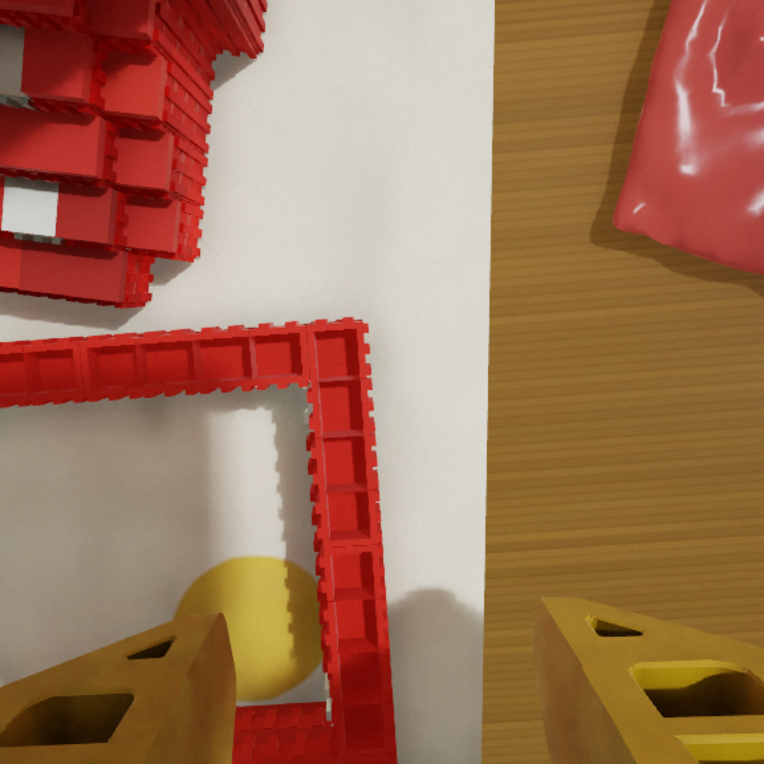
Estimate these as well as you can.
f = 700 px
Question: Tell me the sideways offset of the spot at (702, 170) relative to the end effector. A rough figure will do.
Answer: 16 cm right

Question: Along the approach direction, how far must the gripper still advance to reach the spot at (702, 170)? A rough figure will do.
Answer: Around 28 cm

